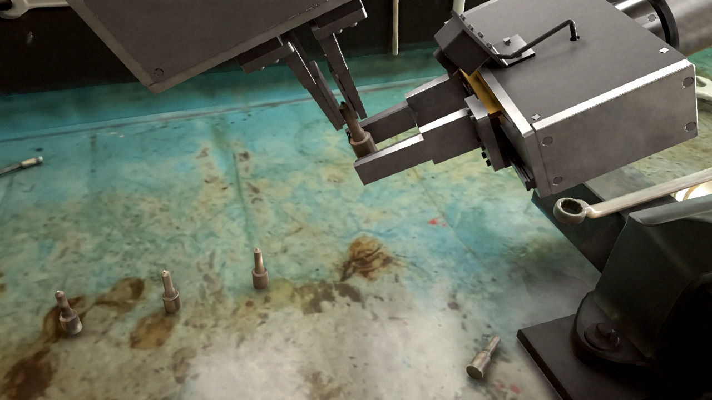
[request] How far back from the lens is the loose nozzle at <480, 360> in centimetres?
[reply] roughly 45.6 centimetres
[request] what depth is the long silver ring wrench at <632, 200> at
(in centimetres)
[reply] roughly 46.3 centimetres
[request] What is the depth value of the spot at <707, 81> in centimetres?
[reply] roughly 85.5 centimetres
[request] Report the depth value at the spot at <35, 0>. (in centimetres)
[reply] roughly 64.0 centimetres
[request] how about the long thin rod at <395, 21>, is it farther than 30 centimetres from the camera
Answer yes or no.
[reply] yes
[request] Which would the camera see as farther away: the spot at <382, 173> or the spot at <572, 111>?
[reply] the spot at <382, 173>
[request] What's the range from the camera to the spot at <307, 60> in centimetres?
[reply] roughly 31.5 centimetres
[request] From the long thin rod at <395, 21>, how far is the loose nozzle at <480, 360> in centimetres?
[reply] roughly 50.8 centimetres
